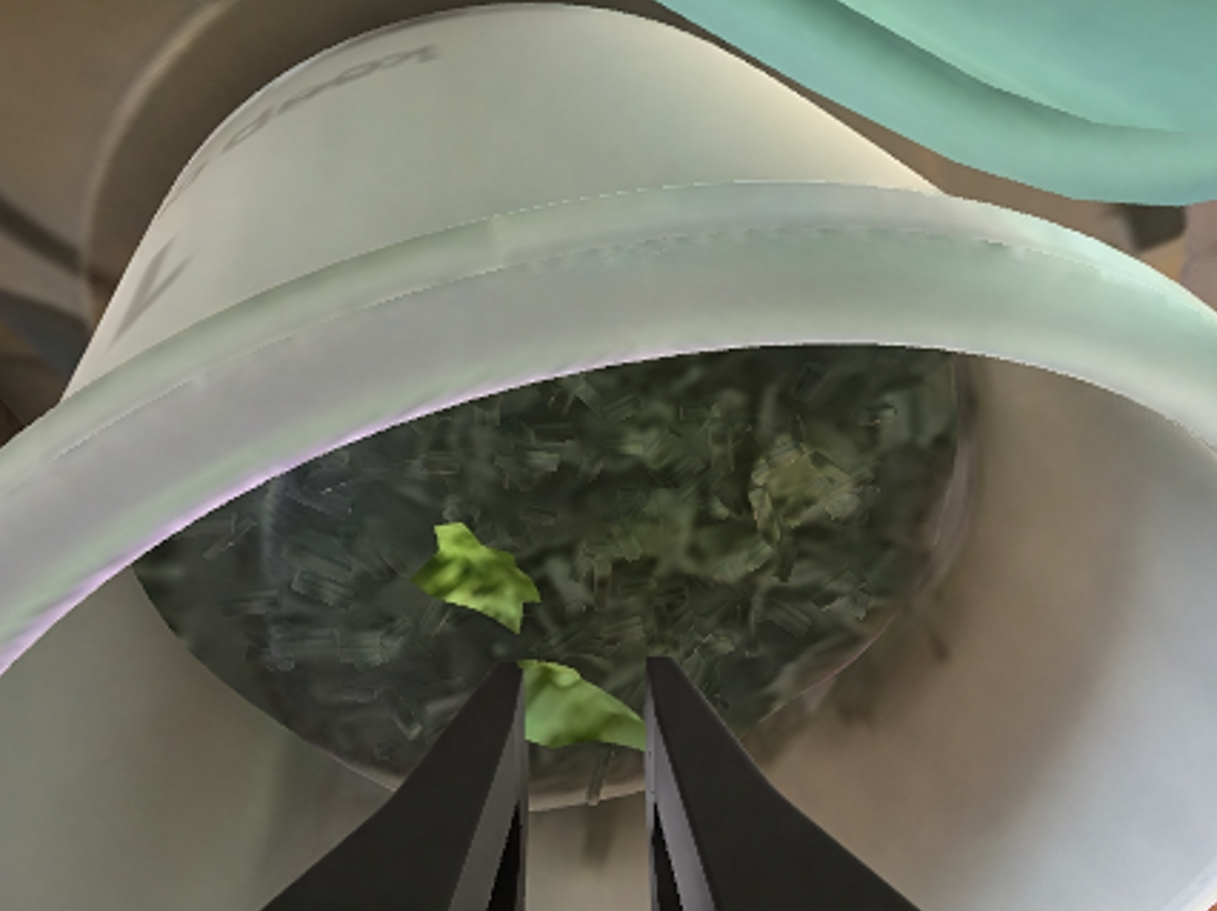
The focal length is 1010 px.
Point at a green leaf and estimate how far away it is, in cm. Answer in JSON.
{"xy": [561, 686], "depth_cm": 10.8}
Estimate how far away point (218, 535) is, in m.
0.149
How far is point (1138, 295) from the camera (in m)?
0.068
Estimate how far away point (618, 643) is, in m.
0.170
